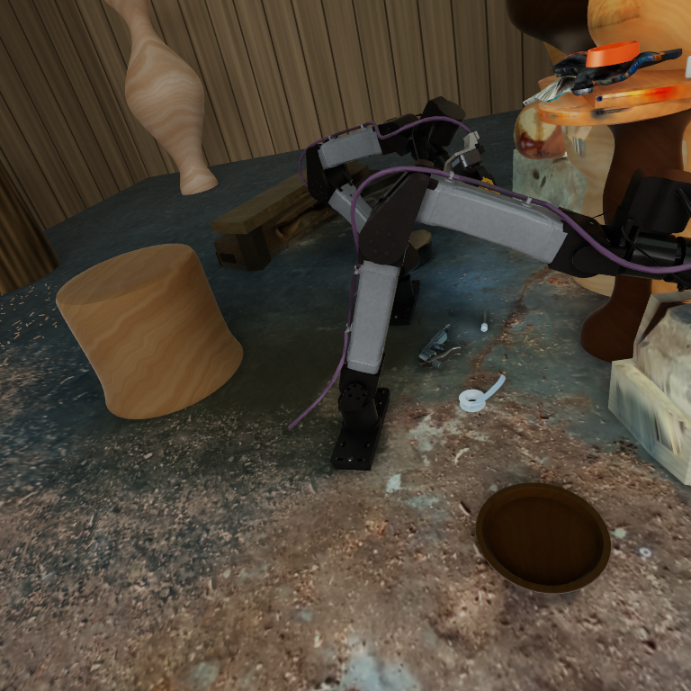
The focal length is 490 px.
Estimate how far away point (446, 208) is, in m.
0.609
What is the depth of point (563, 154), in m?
1.364
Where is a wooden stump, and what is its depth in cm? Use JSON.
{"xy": [160, 335], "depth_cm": 102.0}
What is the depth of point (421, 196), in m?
0.592
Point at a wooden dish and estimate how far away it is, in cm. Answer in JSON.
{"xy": [560, 537], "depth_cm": 63.8}
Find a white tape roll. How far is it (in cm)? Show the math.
Pixel: (464, 396)
Opposite edges: (459, 406), (498, 389)
Size in pixels = √((498 - 459)² + (406 - 389)²) = 43 px
True size ≈ 7.7 cm
Distance = focal length × true size / size in pixels = 490 × 7.7 / 43 = 87.7 cm
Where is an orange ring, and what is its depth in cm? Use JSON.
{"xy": [623, 50], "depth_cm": 65.4}
